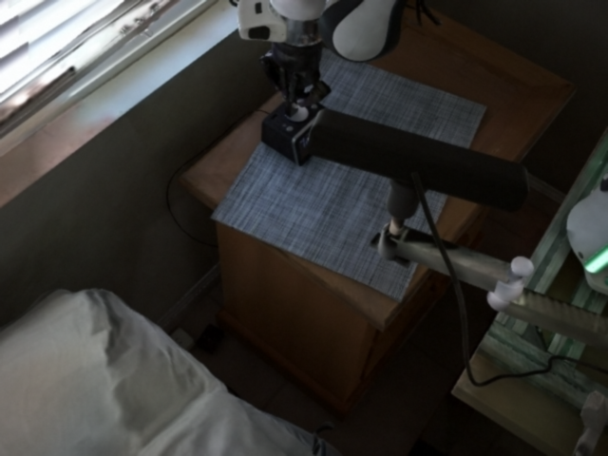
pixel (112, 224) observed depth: 1.20 m.
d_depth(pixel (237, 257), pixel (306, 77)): 0.30 m.
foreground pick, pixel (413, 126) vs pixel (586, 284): Pixel (586, 284).
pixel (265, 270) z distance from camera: 1.26 m.
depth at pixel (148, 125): 1.12 m.
